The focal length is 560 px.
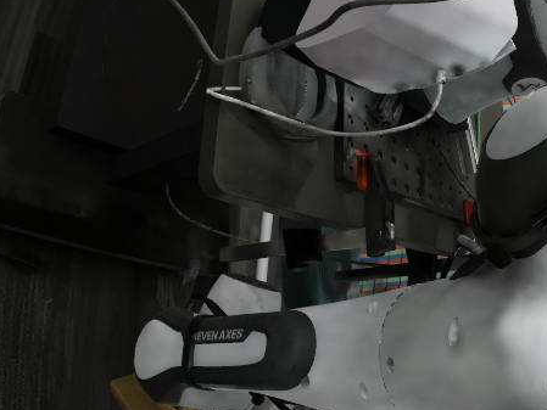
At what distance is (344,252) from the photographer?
5.426 ft

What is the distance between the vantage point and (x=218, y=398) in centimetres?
52.2

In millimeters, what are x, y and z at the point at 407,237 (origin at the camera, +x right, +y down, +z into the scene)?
(151, 39, 621)

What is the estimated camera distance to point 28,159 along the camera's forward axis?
106.4 centimetres

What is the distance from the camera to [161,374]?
1.617 feet

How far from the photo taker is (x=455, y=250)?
1.162 feet

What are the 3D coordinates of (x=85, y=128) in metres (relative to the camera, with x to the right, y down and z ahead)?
(-0.389, -0.149, 1.105)

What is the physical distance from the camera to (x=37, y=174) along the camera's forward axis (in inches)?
42.27

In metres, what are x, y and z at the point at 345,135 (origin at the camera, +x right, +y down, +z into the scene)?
(0.054, -0.053, 0.419)

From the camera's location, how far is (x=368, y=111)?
1.896 ft

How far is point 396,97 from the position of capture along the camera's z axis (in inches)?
22.80

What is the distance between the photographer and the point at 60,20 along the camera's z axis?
4.268ft
